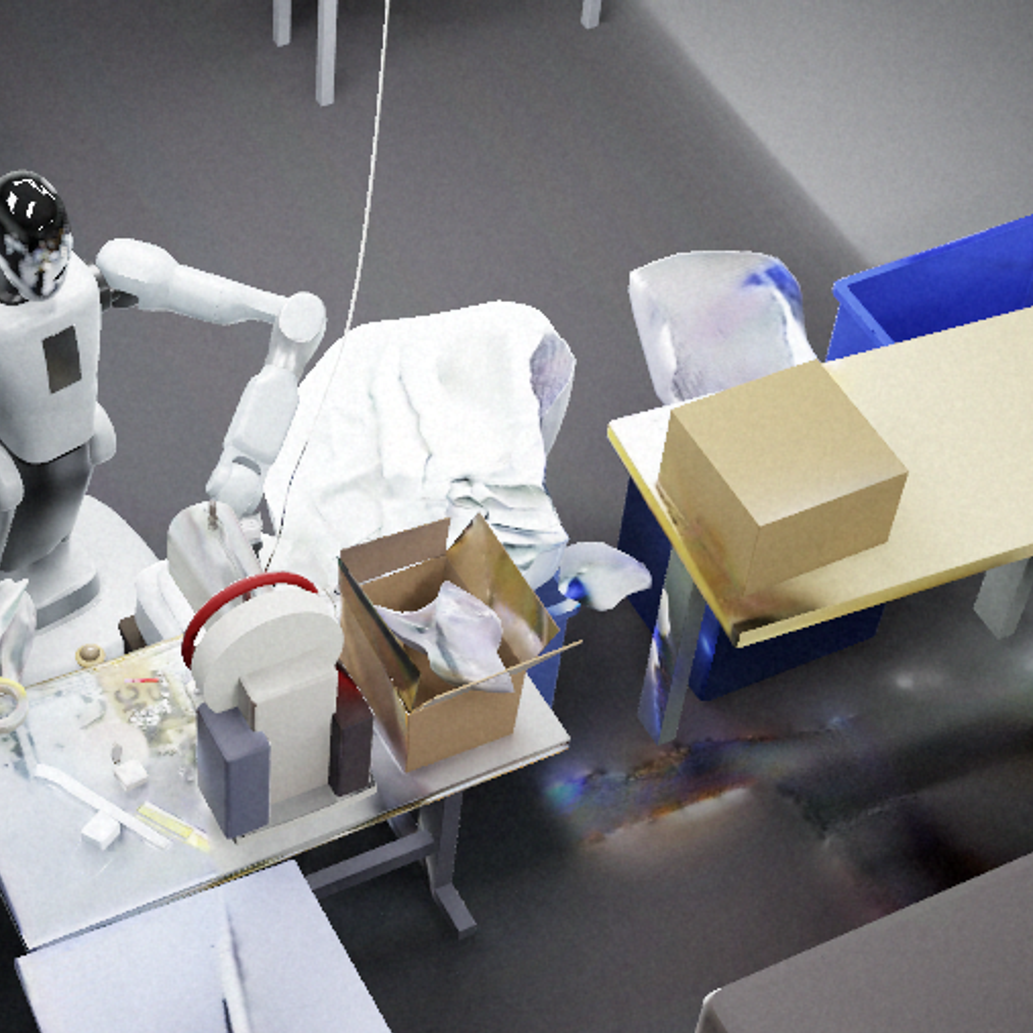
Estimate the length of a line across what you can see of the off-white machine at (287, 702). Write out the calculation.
Physical size ≈ 29.2 cm
Opposite edges: (195, 735), (354, 680)
Size in the image = √((354 − 195)² + (735 − 680)²) = 168 px
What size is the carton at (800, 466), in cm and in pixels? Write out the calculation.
Physical size ≈ 41.5 cm
Opposite edges: (680, 513), (882, 436)
Size in the image = √((882 − 680)² + (513 − 436)²) = 216 px
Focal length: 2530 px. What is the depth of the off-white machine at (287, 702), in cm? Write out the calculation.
Depth = focal length × physical size ÷ size in the image = 2530 × 29.2 ÷ 168 = 439.7 cm
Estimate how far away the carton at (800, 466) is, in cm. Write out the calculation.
Depth = focal length × physical size ÷ size in the image = 2530 × 41.5 ÷ 216 = 486.1 cm
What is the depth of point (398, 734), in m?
4.533
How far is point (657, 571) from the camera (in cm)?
560.8
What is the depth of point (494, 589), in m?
4.571
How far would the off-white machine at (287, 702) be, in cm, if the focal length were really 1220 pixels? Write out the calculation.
Depth = focal length × physical size ÷ size in the image = 1220 × 29.2 ÷ 168 = 212.0 cm
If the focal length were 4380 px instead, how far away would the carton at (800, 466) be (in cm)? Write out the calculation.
Depth = focal length × physical size ÷ size in the image = 4380 × 41.5 ÷ 216 = 841.5 cm
